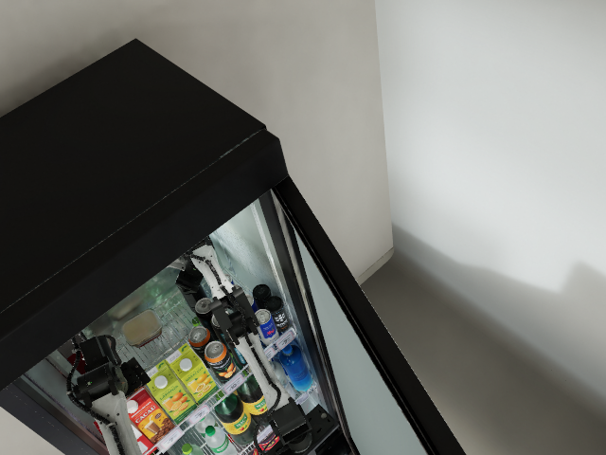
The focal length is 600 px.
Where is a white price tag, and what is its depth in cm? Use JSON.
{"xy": [232, 383], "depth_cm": 174.3}
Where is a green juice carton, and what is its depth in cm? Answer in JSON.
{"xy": [198, 389], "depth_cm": 167.2}
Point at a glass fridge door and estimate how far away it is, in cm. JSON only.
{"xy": [384, 389], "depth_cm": 113.1}
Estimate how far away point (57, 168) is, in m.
1.25
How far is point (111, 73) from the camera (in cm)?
143.7
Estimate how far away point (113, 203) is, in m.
1.15
